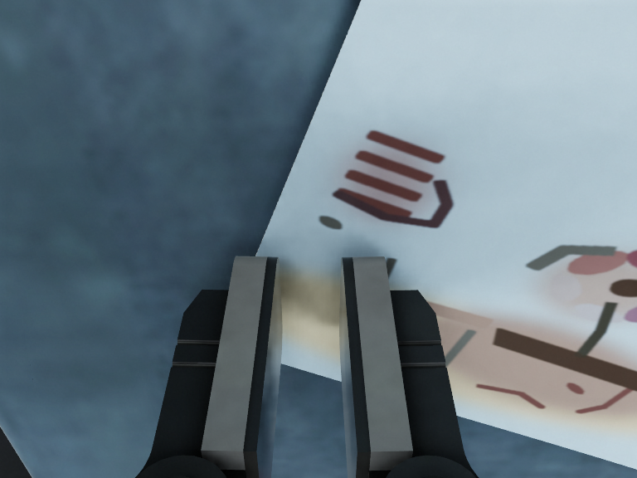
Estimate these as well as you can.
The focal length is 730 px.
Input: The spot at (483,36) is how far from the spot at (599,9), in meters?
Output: 0.014 m
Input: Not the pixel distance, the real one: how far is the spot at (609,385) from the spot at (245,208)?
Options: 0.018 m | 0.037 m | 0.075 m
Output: 0.075 m
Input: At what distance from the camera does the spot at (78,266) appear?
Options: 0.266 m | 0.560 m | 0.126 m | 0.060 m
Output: 0.126 m
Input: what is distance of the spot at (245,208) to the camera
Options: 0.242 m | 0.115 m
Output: 0.115 m
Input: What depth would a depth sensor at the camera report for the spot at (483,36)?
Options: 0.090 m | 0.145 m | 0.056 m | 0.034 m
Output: 0.090 m
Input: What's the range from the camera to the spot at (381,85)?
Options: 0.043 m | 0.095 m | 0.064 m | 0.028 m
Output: 0.095 m
